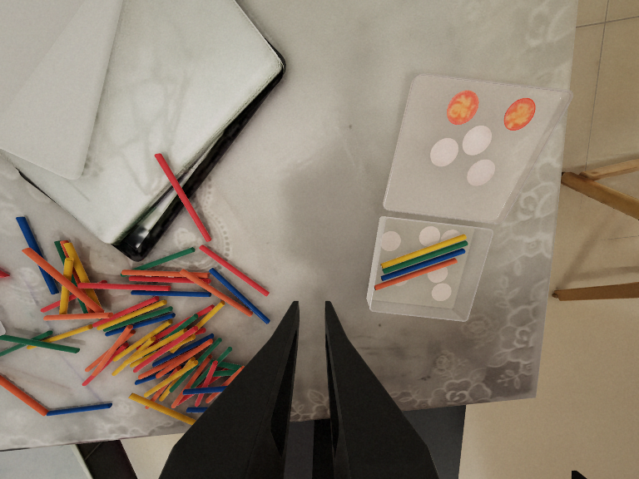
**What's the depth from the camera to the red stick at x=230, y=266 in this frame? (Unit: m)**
0.178 meters

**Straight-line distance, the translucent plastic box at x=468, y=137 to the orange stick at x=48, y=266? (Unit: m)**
0.346 meters

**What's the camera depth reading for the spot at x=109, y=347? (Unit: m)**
0.204 meters

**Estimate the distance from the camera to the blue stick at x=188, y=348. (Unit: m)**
0.197 meters

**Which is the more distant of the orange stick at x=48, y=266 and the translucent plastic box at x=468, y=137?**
the orange stick

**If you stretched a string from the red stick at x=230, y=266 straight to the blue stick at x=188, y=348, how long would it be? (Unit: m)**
0.100 meters

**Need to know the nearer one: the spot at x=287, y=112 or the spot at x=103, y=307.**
the spot at x=287, y=112

